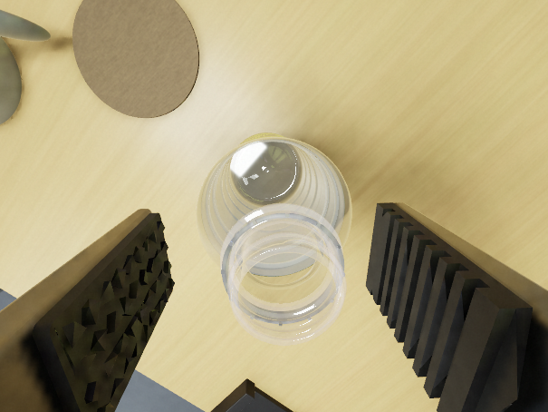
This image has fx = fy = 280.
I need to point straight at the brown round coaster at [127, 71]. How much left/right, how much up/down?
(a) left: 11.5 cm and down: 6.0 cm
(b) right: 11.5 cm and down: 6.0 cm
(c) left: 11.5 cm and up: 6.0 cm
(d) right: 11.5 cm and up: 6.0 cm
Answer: c
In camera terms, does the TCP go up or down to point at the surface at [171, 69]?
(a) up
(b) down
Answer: a
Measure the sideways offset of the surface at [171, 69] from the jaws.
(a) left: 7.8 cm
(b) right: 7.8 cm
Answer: a
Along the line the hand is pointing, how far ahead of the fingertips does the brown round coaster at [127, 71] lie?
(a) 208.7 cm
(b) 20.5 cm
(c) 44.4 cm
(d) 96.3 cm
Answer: b
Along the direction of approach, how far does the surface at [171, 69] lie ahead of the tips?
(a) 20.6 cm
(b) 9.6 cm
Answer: a
